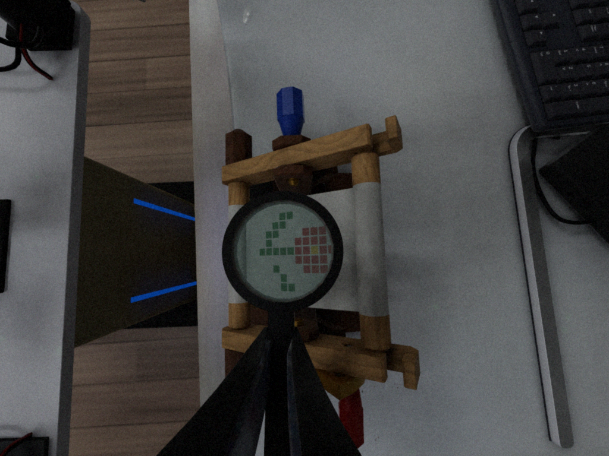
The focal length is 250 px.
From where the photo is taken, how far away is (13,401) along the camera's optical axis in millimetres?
303

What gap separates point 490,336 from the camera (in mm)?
255

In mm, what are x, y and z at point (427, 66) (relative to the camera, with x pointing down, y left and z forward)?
(-185, -141, 286)

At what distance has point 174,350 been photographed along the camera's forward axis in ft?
3.402

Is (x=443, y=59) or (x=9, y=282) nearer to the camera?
(x=443, y=59)

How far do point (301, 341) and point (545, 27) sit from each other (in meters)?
0.392

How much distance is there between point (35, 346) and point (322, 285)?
42.0 cm

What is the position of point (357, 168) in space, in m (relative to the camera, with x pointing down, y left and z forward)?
(-0.034, -0.030, 0.142)

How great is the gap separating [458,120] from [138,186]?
666 mm

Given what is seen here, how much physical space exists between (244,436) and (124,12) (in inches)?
70.25

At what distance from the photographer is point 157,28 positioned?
46.79 inches

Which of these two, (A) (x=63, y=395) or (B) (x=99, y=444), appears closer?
(A) (x=63, y=395)

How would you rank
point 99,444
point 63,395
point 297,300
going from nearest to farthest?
point 297,300
point 63,395
point 99,444

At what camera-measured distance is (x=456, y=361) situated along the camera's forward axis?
0.253 metres

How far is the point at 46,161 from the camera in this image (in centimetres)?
33.4

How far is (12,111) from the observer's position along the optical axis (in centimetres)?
34.2

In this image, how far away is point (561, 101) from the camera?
25.1 centimetres

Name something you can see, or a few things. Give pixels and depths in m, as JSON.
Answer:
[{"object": "side bar", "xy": [257, 166], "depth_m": 0.173}, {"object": "magnifier", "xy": [276, 234], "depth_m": 0.102}, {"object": "blue handled peg", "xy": [285, 105], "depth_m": 0.167}]
